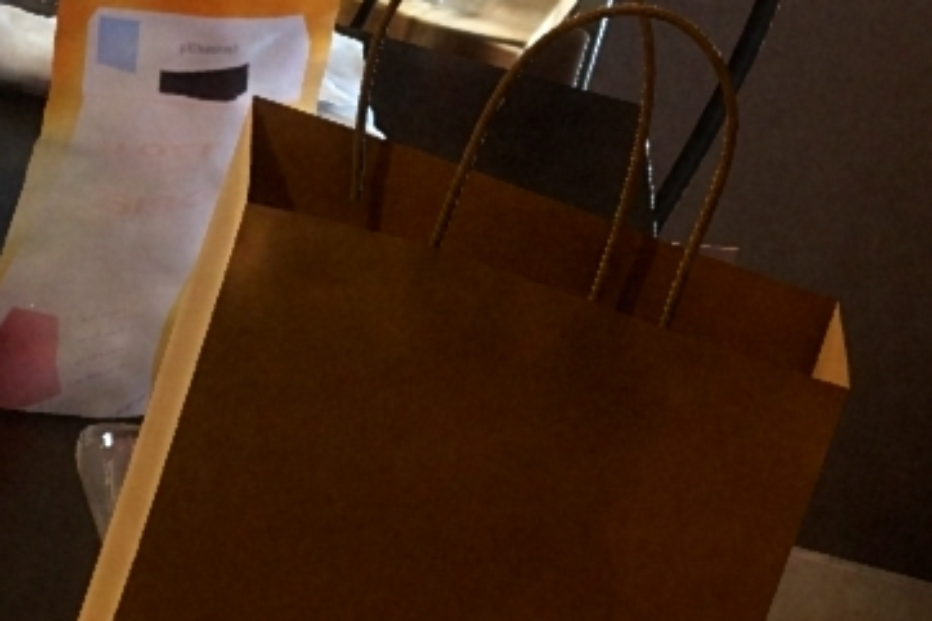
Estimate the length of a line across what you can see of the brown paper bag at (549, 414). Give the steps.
Actual size ≈ 22.5 cm
Edge pixels: (185, 293), (808, 501)
Size in the image = √((808 - 185)² + (501 - 293)²) = 657 px
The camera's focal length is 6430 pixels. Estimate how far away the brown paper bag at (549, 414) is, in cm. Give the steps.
Distance = focal length · actual size / size in the image = 6430 · 22.5 / 657 = 220.2 cm
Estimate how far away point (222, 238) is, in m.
2.204
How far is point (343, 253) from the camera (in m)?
2.141
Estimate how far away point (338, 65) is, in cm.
322.2
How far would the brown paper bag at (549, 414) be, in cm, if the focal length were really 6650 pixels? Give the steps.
Distance = focal length · actual size / size in the image = 6650 · 22.5 / 657 = 227.7 cm
